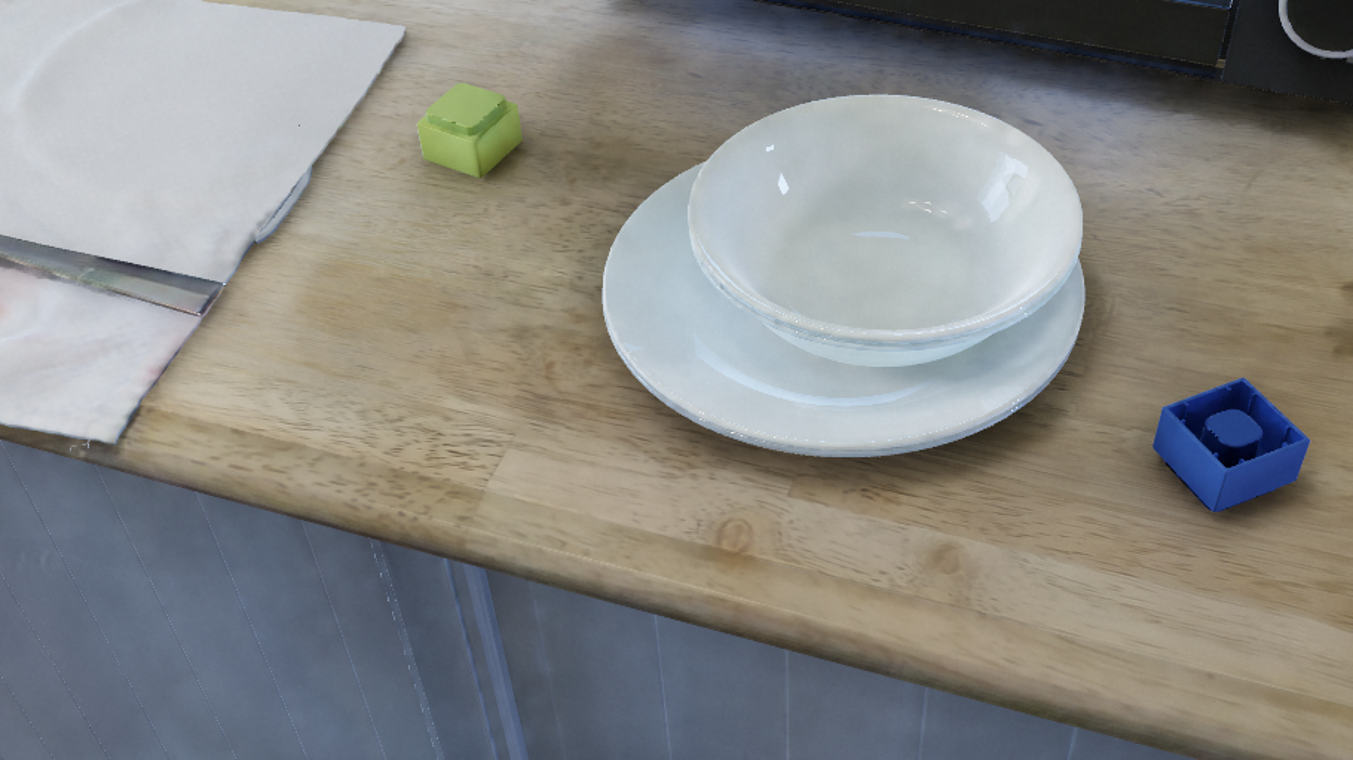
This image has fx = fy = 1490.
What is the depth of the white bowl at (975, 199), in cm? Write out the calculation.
Real size ≈ 13.6 cm
Opposite edges: (688, 218), (1082, 218)
Size in the image = 1082 - 688 = 394 px
Distance = focal length · real size / size in the image = 1490 · 13.6 / 394 = 51.4 cm
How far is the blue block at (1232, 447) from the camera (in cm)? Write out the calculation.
Real size ≈ 3.9 cm
Opposite edges: (1183, 399), (1274, 489)
Size in the image = √((1274 - 1183)² + (489 - 399)²) = 128 px
Distance = focal length · real size / size in the image = 1490 · 3.9 / 128 = 45.4 cm
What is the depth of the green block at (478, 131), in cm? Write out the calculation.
Real size ≈ 4.3 cm
Opposite edges: (426, 114), (518, 145)
Size in the image = √((518 - 426)² + (145 - 114)²) = 97 px
Distance = focal length · real size / size in the image = 1490 · 4.3 / 97 = 66.1 cm
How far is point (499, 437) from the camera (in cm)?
52.5
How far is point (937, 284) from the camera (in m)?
0.543
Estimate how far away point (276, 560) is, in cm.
63.4
